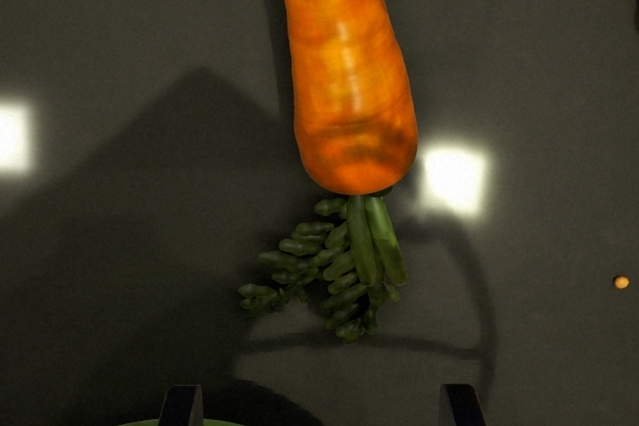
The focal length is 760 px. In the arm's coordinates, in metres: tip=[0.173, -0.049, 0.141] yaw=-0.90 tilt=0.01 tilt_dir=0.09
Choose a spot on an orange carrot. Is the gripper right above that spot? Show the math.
Orange carrot: at (336, 57)
Where the gripper would land: (313, 193)
Error right in the picture ~ 0.005 m
Error up in the picture ~ 0.061 m
Picture right, in the arm's axes = (cos(yaw), sin(yaw)) = (cos(-0.90), sin(-0.90)) = (0.622, -0.783)
Picture up, in the arm's axes = (-sin(yaw), cos(yaw)) = (0.783, 0.622)
Move = error right * picture right + error up * picture up = 0.005 * (0.622, -0.783) + 0.061 * (0.783, 0.622) = (0.051, 0.034) m
Target = tip + move = (0.173, -0.049) + (0.051, 0.034) = (0.224, -0.015) m
Distance to move = sqrt(0.051**2 + 0.034**2) = 0.061 m
Lined up (within 0.02 m)? 0.061 >= 0.02, so no
